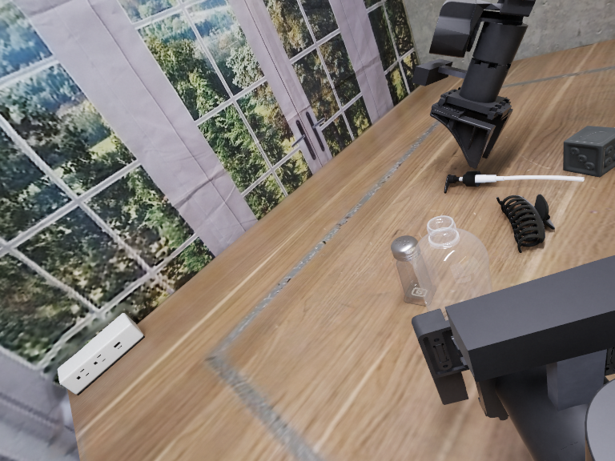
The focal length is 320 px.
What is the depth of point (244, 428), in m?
0.398
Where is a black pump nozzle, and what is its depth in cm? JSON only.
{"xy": [474, 177], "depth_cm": 57.8}
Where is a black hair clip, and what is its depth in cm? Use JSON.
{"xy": [542, 207], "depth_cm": 44.1}
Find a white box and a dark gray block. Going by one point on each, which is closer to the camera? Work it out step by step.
White box: at (99, 357), depth ~ 59.3 cm
Dark gray block: at (599, 146), depth ~ 46.8 cm
Depths: 46.8 < 59.3
Closer to the camera: dark gray block
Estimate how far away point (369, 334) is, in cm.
43.5
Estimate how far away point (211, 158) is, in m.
0.746
